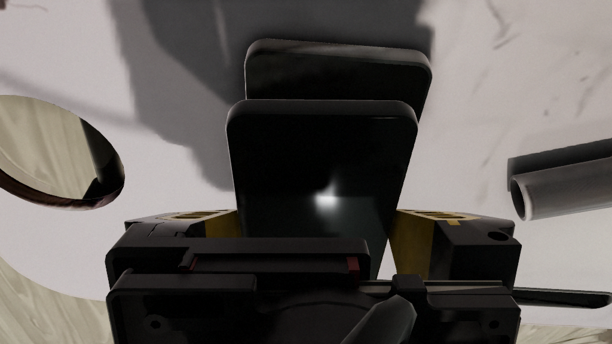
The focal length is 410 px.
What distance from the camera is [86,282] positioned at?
308mm

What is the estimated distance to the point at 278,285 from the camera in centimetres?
10.2

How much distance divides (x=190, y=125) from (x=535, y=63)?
0.16 m

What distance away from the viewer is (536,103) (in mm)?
194

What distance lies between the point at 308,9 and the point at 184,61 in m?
0.06

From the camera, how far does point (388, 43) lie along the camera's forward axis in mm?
175

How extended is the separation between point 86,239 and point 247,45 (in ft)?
0.60

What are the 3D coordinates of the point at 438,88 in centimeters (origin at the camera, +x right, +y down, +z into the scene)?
(6.1, -3.8, 18.9)

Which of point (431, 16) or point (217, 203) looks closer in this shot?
point (431, 16)

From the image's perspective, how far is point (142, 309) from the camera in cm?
10.1

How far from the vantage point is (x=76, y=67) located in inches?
7.29

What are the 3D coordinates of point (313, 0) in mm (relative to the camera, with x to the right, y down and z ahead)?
(3, -68, 163)

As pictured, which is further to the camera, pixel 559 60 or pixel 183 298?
pixel 559 60

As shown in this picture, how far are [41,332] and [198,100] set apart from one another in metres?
0.98

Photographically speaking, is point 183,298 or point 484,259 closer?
point 183,298

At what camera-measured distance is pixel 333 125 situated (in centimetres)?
14.6

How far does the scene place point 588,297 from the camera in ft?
1.06
